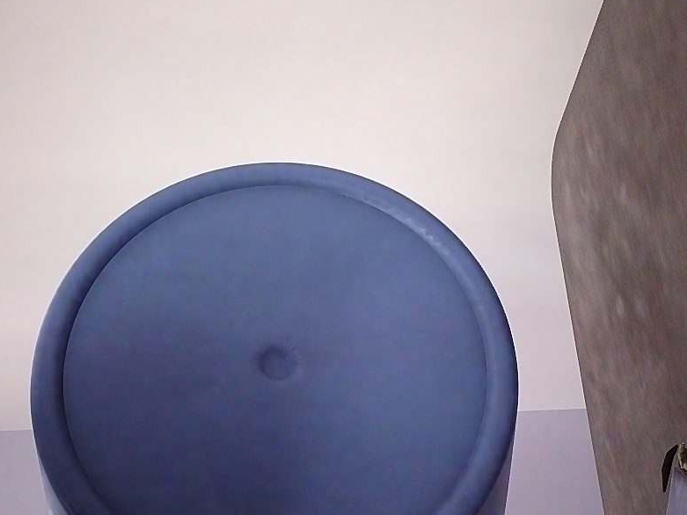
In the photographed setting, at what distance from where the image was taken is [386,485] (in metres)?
0.115

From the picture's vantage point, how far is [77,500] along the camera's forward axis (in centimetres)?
11.3

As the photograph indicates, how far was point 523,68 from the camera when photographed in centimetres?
88.0

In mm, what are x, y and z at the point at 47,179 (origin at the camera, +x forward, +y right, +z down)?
(989, -274, -72)

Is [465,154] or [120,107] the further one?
[465,154]

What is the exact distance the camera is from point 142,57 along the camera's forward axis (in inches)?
33.21

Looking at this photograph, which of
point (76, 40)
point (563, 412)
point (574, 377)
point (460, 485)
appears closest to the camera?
point (460, 485)

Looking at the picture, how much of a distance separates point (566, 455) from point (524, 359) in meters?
0.229

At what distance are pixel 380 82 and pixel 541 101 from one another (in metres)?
0.145

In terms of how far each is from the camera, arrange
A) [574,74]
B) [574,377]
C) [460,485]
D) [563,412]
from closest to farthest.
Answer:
[460,485] → [574,74] → [574,377] → [563,412]

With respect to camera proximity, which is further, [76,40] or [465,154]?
[465,154]

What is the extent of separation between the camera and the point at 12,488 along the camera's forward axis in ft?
4.973

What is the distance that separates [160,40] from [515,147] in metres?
0.344

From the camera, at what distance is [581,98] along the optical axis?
0.872 meters

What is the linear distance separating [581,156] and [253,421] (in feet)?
2.603

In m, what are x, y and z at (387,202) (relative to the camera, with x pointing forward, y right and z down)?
(0.132, 0.005, -0.007)

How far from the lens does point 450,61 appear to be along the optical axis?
2.845ft

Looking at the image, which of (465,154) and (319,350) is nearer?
(319,350)

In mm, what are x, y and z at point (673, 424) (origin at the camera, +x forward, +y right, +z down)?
(686, 213, 107)

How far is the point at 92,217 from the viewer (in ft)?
3.449

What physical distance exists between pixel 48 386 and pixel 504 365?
0.168 feet

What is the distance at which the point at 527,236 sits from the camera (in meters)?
1.130
